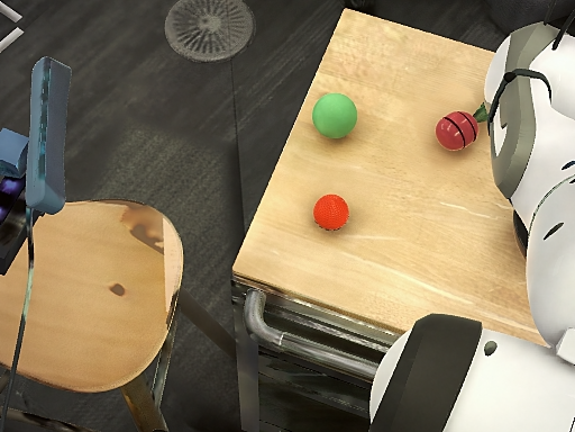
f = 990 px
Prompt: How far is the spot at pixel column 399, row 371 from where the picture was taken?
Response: The camera is 57 centimeters from the spot at pixel column 399, row 371.

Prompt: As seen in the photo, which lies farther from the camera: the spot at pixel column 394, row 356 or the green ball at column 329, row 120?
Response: The green ball at column 329, row 120, it's more distant.

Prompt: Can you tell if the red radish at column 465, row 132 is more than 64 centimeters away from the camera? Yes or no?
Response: Yes.

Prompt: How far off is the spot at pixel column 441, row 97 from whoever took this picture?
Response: Estimated at 138 centimeters.

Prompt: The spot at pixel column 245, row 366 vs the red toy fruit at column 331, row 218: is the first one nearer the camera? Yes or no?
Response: No.

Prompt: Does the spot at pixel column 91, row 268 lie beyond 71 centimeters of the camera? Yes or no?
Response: Yes.

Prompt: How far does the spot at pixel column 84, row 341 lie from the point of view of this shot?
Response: That's 128 centimeters.

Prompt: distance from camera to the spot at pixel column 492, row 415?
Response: Its depth is about 55 centimeters.

